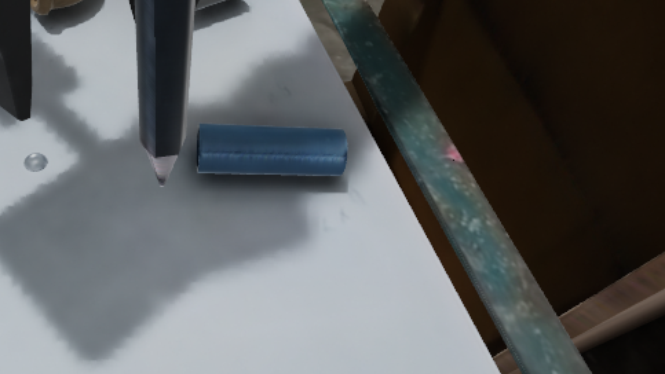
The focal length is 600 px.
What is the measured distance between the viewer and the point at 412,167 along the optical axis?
336 mm

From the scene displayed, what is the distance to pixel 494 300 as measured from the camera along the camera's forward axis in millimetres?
304

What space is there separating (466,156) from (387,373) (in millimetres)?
560

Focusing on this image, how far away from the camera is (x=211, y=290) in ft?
0.823

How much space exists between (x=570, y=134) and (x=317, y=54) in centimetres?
36.8

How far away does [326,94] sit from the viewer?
324mm

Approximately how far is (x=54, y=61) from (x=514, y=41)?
51.0 centimetres

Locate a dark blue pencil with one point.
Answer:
(154, 14)

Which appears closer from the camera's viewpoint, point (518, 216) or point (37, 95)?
point (37, 95)

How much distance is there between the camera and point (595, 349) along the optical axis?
118.5 cm

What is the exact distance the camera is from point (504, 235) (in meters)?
0.327

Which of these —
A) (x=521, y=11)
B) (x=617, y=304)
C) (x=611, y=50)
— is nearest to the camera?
(x=617, y=304)

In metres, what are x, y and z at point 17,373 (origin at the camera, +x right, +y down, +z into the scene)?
(-0.115, 0.068, 0.216)

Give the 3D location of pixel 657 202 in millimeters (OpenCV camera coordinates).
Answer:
(278, 13, 536)

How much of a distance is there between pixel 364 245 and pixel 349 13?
17.8 cm

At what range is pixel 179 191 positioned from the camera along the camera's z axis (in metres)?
0.271

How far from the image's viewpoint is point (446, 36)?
30.47 inches
